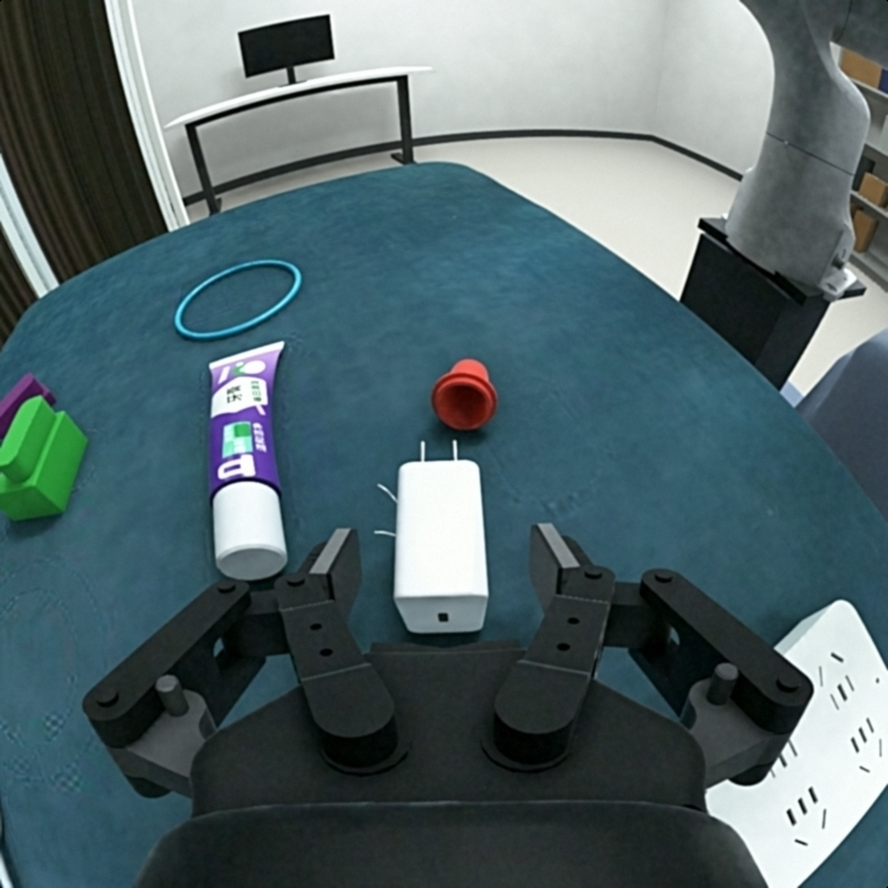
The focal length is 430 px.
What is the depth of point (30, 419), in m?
0.18
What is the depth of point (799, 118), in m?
0.23
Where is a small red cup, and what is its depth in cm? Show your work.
Location: (478, 403)
Edge pixels: (445, 374), (488, 421)
Size in pixels = sqrt((488 - 445)^2 + (421 - 374)^2) = 64 px
Actual size ≈ 3.4 cm
Depth = focal length * actual size / size in pixels = 430 * 3.4 / 64 = 22.8 cm
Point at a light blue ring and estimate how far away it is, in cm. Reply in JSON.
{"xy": [297, 278], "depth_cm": 32.9}
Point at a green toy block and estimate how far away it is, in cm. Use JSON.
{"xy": [31, 440], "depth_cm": 17.9}
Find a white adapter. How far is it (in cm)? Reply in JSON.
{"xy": [449, 571], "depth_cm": 12.9}
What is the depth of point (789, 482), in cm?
19.6
